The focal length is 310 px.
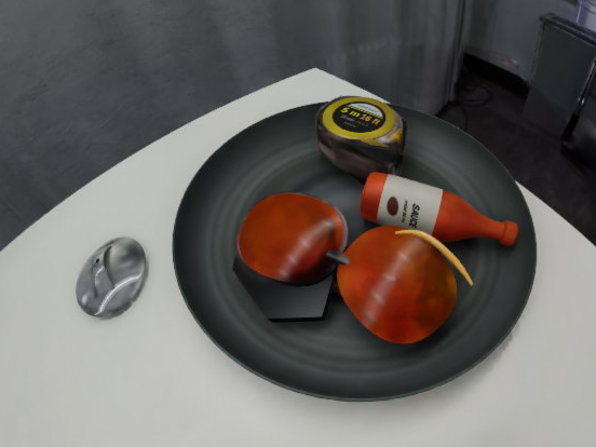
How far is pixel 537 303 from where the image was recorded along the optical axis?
171mm

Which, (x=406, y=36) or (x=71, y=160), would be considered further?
(x=406, y=36)

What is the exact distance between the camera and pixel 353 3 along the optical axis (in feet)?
2.801

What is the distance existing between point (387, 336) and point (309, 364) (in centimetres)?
4.5

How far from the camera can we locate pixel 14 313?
212mm

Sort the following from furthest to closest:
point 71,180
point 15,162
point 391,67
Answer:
point 391,67 → point 71,180 → point 15,162

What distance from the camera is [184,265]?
19.1cm

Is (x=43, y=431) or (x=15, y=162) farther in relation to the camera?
(x=15, y=162)

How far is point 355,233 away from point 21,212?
83.4cm

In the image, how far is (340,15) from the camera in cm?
84.8

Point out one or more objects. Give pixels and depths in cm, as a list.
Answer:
- red ketchup bottle (404, 200): 19.2 cm
- tape measure (378, 144): 21.3 cm

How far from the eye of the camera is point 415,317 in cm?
14.8

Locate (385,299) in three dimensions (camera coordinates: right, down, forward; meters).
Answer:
(0.046, 0.040, 0.156)

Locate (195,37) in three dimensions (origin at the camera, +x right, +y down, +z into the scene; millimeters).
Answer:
(-263, -477, 678)

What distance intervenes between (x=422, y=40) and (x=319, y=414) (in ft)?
4.835

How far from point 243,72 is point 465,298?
2.781 feet

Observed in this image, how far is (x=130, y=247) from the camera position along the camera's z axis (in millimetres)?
235

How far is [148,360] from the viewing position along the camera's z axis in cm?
18.2
